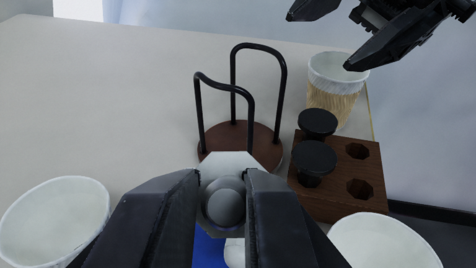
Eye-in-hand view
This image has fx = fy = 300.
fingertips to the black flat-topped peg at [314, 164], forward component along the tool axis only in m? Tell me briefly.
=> Close to 0.166 m.
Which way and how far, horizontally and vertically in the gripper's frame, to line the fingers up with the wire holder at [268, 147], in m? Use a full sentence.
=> The gripper should go 0.039 m to the right and 0.127 m down.
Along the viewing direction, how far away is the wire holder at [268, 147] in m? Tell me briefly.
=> 0.369 m.
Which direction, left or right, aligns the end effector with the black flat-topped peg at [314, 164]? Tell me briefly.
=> The black flat-topped peg at [314, 164]? right.
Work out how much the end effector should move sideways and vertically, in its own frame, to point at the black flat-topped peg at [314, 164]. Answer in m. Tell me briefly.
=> It's 0.069 m to the right and 0.094 m down.
